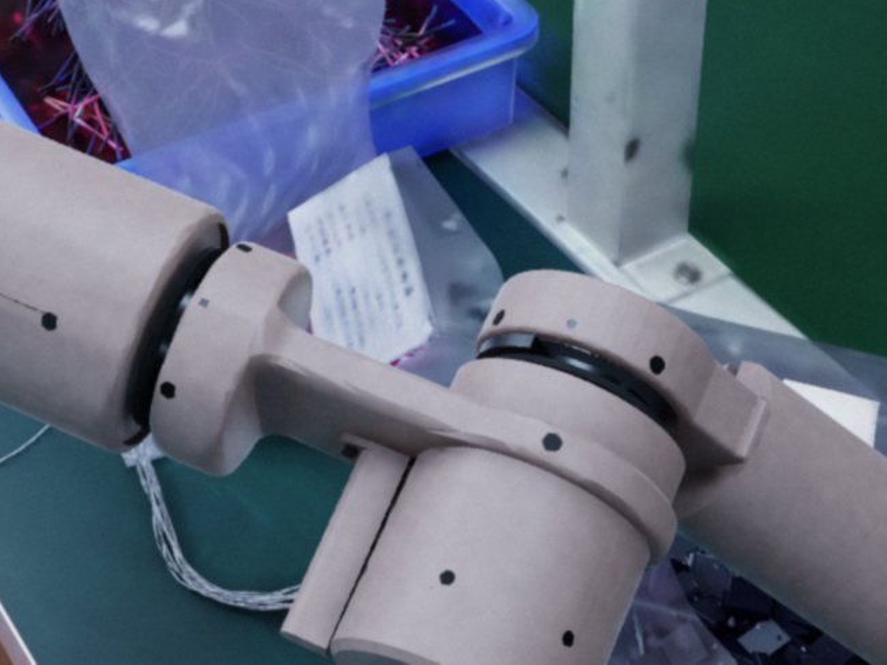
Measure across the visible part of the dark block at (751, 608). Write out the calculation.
Actual size ≈ 1.8 cm
Edge pixels: (721, 603), (774, 613)
Size in pixels = √((774 - 721)² + (613 - 603)²) = 54 px
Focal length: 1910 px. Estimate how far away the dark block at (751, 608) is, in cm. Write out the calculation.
Depth = focal length × actual size / size in pixels = 1910 × 1.8 / 54 = 63.7 cm
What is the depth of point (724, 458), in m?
0.46
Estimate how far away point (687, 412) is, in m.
0.45
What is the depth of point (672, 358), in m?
0.45
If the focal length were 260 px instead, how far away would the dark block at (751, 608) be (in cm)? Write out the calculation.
Depth = focal length × actual size / size in pixels = 260 × 1.8 / 54 = 8.7 cm
